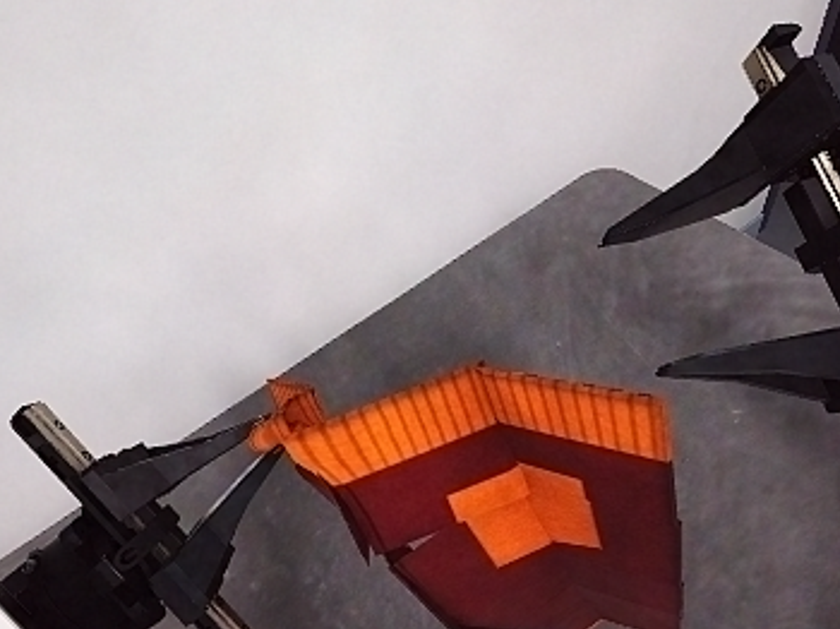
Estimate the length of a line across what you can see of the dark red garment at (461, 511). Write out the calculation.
Real size ≈ 23.3 cm
Edge pixels: (307, 480), (681, 555)
Size in the image = √((681 − 307)² + (555 − 480)²) = 381 px
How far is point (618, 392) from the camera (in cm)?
19.4
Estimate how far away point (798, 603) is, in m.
0.577
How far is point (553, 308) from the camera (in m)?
0.896
